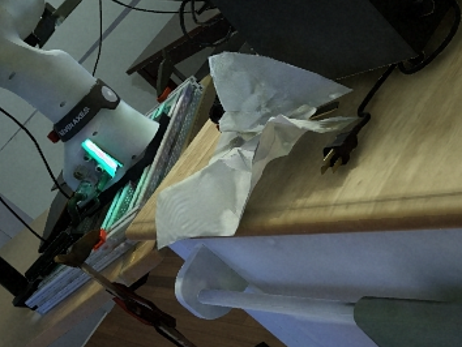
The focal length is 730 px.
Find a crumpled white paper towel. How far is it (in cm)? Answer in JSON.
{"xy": [192, 205], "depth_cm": 80.0}
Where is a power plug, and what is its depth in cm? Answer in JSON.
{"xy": [343, 150], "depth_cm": 67.8}
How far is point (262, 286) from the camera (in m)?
0.98
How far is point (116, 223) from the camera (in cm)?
115.9
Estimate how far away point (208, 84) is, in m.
1.55
